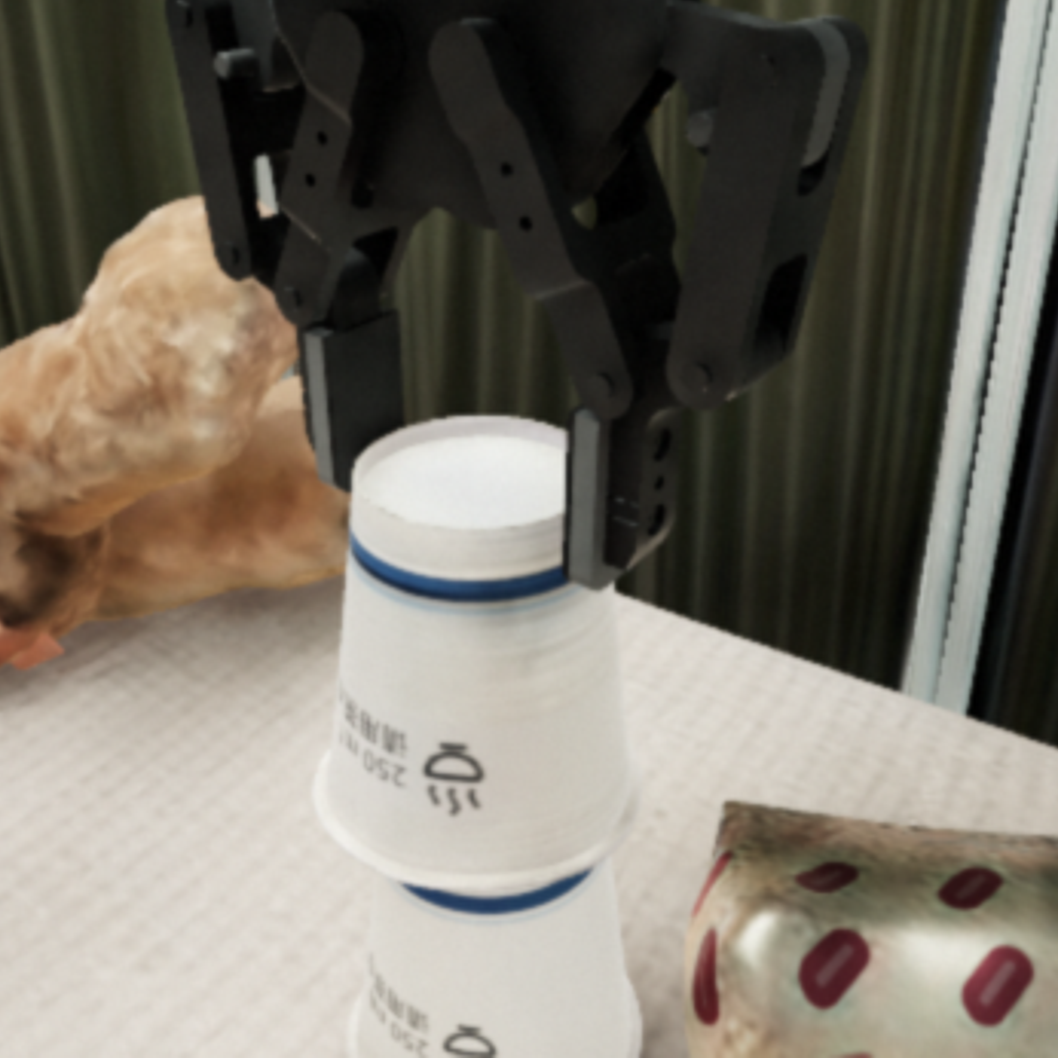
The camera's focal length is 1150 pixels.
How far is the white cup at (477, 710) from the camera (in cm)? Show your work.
Real size ≈ 10.4 cm
Edge pixels: (477, 415), (477, 889)
Apparent size = 889 - 415 = 474 px
Distance from the camera = focal length × real size / apparent size = 1150 × 10.4 / 474 = 25.2 cm
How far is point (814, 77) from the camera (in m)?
0.16
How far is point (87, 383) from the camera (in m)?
0.39
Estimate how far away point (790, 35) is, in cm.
15.7
